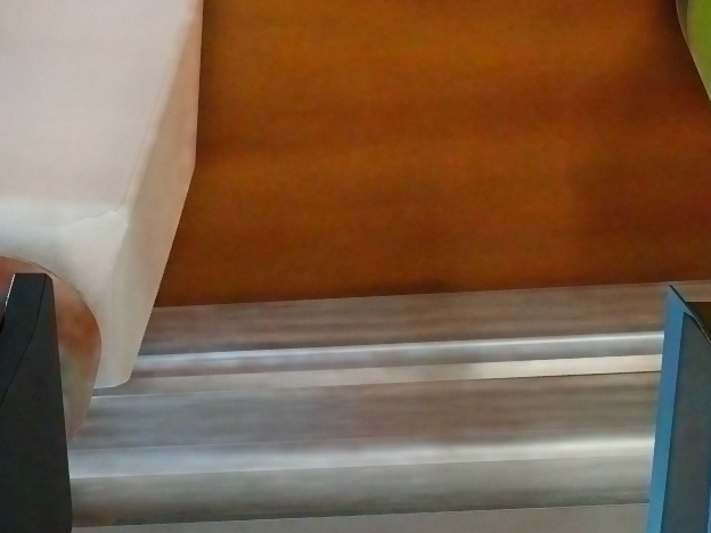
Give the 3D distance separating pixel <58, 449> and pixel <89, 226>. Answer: 45mm.
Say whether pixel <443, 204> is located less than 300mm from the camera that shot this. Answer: Yes.
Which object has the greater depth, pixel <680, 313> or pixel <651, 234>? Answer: Pixel <651, 234>.
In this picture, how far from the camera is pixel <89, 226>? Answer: 144mm.
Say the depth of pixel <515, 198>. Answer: 212mm.
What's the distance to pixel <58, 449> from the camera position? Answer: 104mm.
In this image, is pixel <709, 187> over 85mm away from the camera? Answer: Yes.
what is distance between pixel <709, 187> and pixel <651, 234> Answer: 13mm.
